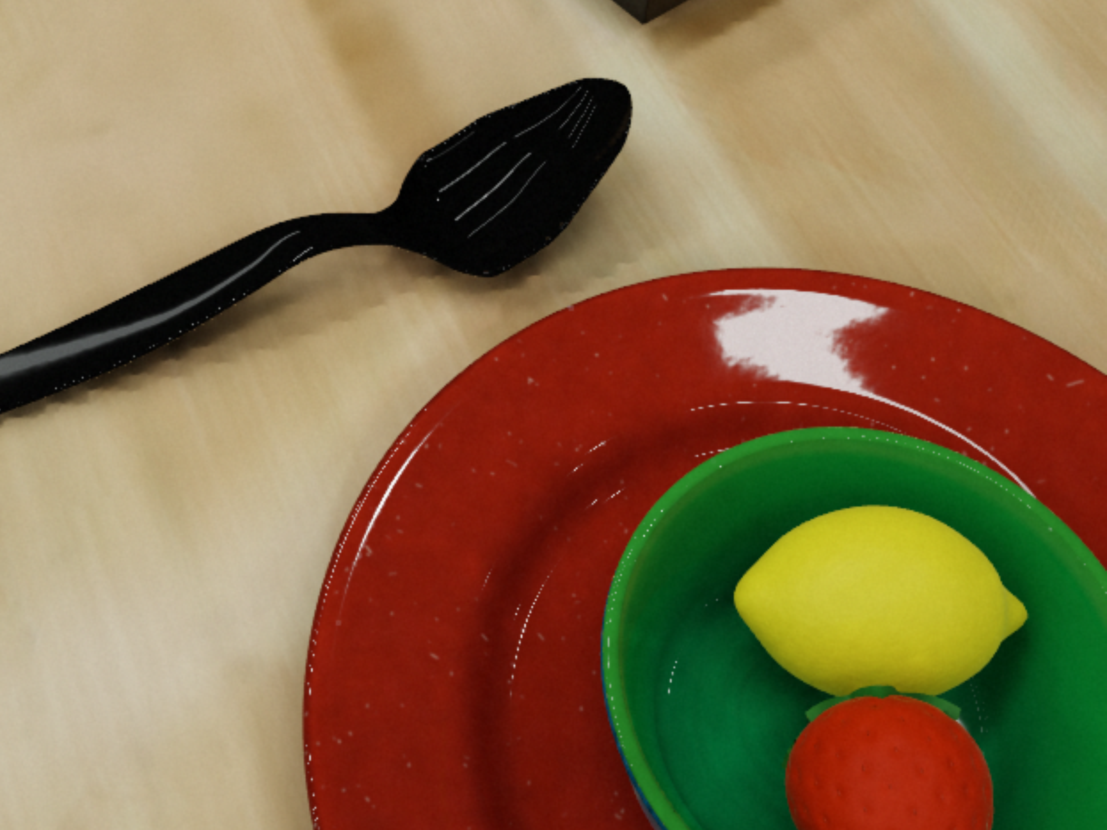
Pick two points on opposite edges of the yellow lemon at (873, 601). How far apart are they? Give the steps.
Real size ≈ 4.9 cm
Edges: (797, 526), (957, 685)
Size in pixels = √((957 - 797)² + (685 - 526)²) = 226 px
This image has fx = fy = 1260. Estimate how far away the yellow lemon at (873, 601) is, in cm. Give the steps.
Depth = focal length × real size / size in pixels = 1260 × 4.9 / 226 = 27.3 cm
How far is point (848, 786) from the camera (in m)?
0.259
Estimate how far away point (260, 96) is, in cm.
42.4
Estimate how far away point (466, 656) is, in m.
0.318
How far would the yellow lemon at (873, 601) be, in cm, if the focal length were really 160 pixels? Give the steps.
Depth = focal length × real size / size in pixels = 160 × 4.9 / 226 = 3.5 cm
